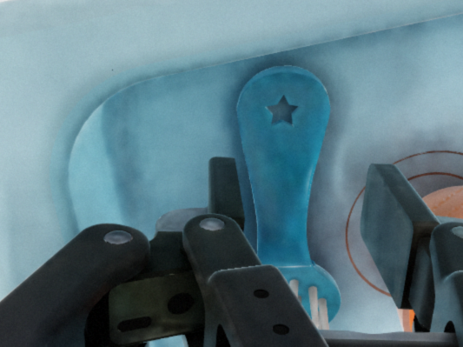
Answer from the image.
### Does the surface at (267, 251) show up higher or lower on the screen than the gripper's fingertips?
lower

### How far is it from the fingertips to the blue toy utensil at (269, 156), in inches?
1.3in

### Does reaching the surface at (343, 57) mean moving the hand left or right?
right

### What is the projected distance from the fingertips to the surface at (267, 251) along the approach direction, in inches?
0.6in

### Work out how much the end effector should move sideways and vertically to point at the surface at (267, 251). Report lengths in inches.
left by 0.2in / down by 1.1in

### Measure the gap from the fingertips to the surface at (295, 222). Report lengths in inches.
1.2in

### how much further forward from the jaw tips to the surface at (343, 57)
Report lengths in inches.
1.4in

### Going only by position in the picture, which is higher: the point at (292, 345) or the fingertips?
the fingertips

